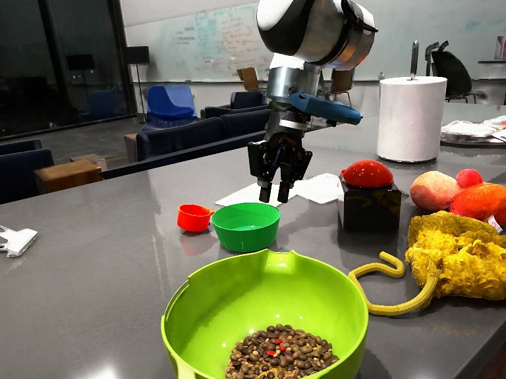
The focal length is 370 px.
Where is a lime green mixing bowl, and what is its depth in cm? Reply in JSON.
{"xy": [286, 289], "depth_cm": 43.5}
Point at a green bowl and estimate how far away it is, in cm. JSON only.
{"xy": [237, 225], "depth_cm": 70.0}
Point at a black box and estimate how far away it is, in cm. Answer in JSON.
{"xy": [377, 201], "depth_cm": 64.1}
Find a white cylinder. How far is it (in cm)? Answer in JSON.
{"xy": [411, 135], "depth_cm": 98.7}
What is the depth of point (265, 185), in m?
0.64
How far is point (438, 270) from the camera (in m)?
0.46
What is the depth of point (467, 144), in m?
1.18
